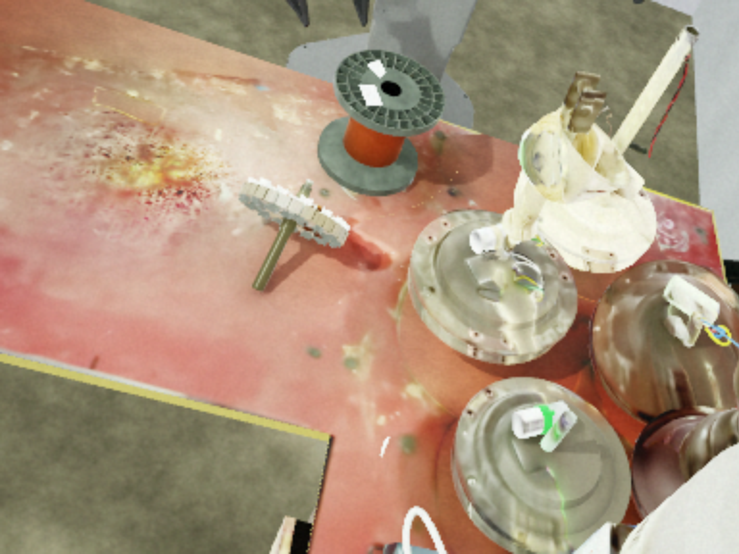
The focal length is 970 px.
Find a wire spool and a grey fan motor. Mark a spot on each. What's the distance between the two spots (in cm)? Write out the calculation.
Wire spool: pixel (382, 116), depth ≈ 123.3 cm
Grey fan motor: pixel (466, 264), depth ≈ 118.8 cm
Difference across the image ≈ 21.7 cm
Depth difference = 123.3 − 118.8 = 4.5 cm
Total distance = √(difference across the image² + depth difference²) = √(21.7² + 4.5²) = 22.2 cm
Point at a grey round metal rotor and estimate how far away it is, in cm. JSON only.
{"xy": [295, 206], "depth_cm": 111.6}
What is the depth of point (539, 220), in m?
1.33
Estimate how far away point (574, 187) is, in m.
1.02
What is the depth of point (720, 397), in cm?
123.5
